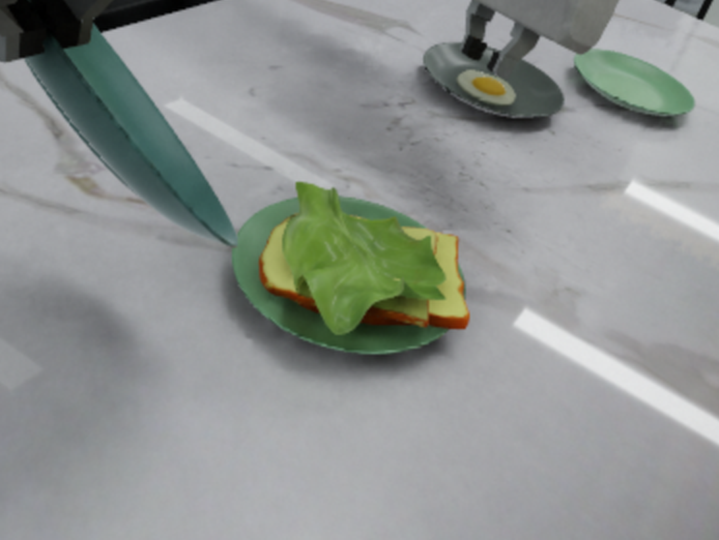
> From the camera's point of view, is the teal plate at (128,113) or the green lettuce at (360,256) farther away?
green lettuce
> Does the camera see the green plate at (609,72) from a shorter distance than the surface at (712,163)?
Nope.
> What's the z-distance of the surface at (132,281) from the camera (centimetres)? Digits only.
52.2
> Going by depth from the camera, is the surface at (101,84) the nearer one relative to the surface at (642,163)?
Yep.
> Is the surface at (528,171) more distant from the camera than 49 centimeters?
Yep.
